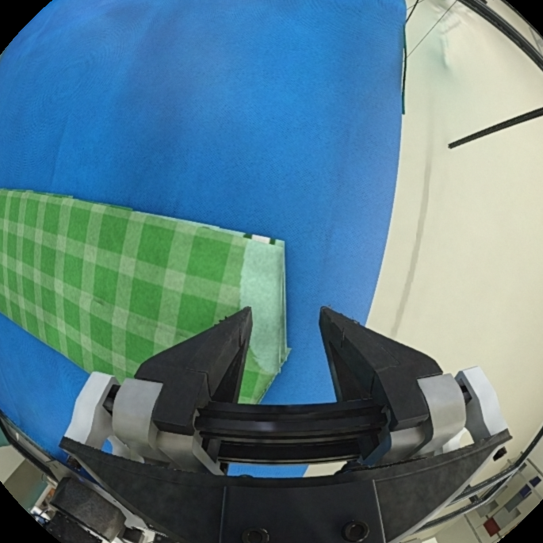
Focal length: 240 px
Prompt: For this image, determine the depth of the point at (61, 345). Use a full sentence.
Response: The z-distance from the camera to the point at (61, 345) is 6.8 in.

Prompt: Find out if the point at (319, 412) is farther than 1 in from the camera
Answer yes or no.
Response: Yes

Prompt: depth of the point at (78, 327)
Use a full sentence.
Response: Along the camera's viewing axis, the point at (78, 327) is 6.4 in out.

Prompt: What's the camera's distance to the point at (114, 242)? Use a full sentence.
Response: The point at (114, 242) sits 6.0 in from the camera.

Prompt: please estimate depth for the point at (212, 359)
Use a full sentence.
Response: The camera is separated from the point at (212, 359) by 2.9 in.

